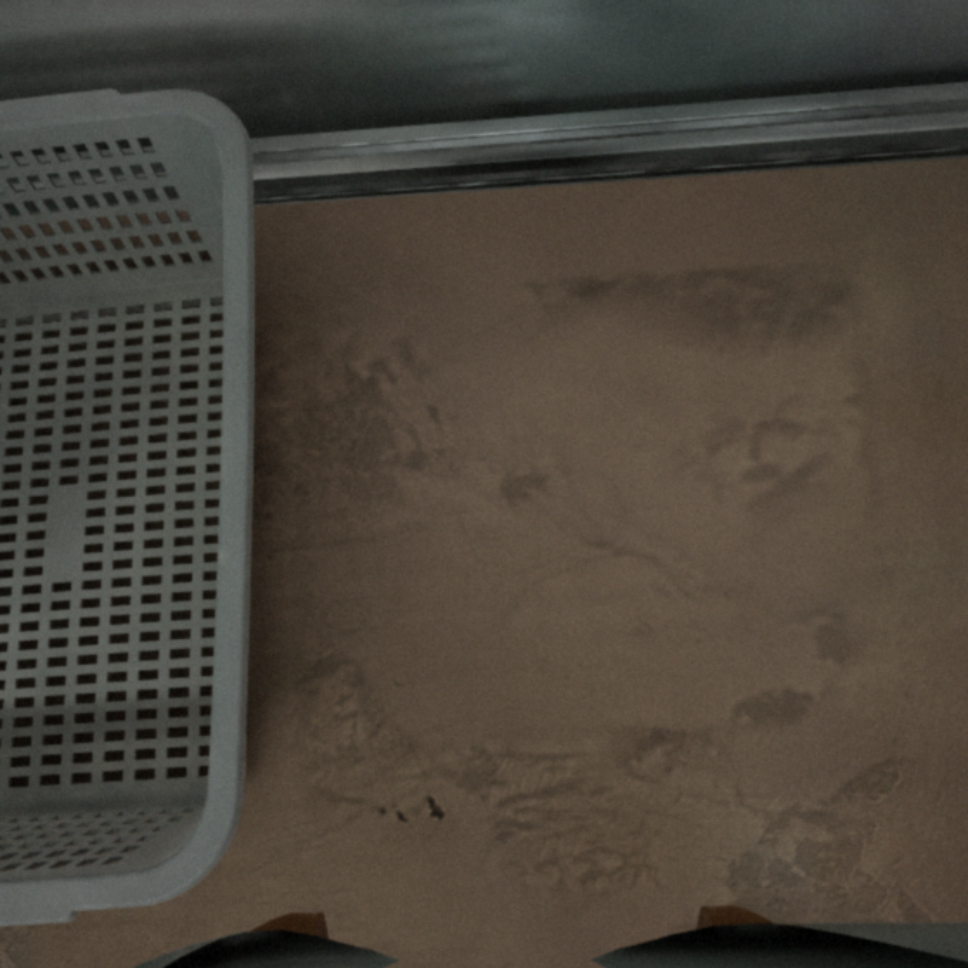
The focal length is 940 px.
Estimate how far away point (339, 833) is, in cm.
44.5
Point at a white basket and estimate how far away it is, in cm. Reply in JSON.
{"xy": [202, 180], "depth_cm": 45.6}
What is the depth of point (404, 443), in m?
0.489
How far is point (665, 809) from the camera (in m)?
0.432
